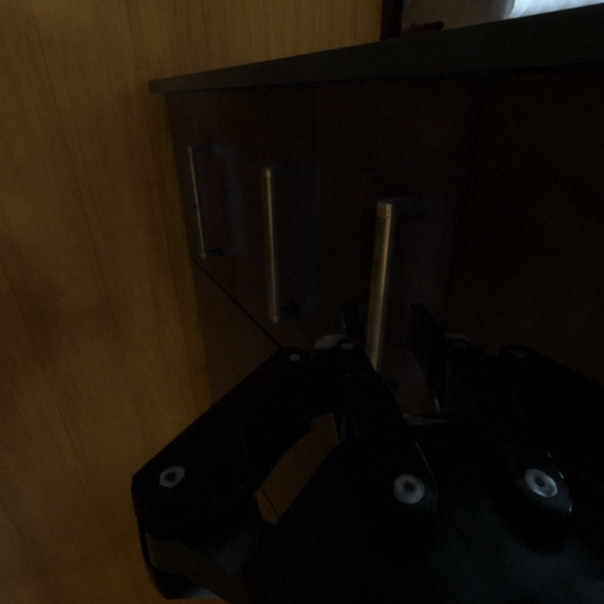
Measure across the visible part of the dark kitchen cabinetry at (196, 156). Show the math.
True size ≈ 31.0 cm
Endpoints: (190, 91), (208, 274)
Size in pixels = √((208 − 190)² + (274 − 91)²) = 184 px
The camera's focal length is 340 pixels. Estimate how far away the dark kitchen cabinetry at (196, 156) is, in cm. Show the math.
Depth = focal length × true size ÷ size in pixels = 340 × 31.0 ÷ 184 = 57.3 cm
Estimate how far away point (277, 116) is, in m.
0.336
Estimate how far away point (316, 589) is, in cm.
5.3
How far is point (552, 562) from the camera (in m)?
0.056
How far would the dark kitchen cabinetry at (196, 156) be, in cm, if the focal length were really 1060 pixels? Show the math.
Depth = focal length × true size ÷ size in pixels = 1060 × 31.0 ÷ 184 = 178.6 cm
